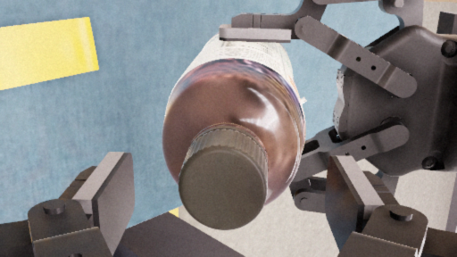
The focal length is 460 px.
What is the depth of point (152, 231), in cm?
79.3
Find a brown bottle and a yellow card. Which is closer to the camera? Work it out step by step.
Brown bottle: pixel (268, 84), depth ≈ 17.6 cm
Yellow card: pixel (36, 43), depth ≈ 35.0 cm
Depths: 17.6 < 35.0
Closer: brown bottle
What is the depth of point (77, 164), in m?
0.403
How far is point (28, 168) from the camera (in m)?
0.371
